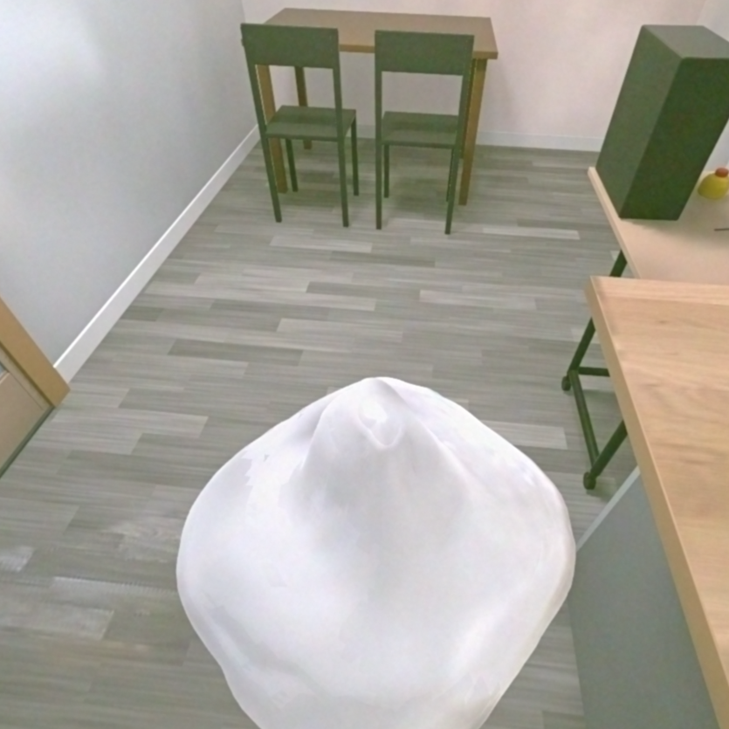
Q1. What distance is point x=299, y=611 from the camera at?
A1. 24.4 centimeters.

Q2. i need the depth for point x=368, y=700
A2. 22.1 centimeters.

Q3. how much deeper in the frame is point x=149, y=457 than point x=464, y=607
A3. 126.4 centimeters.

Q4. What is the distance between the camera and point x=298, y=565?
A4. 25.4 centimeters.

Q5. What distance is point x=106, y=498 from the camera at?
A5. 140.1 centimeters.

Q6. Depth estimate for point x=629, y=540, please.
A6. 84.8 centimeters.

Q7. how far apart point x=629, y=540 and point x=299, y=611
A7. 85.0 centimeters.

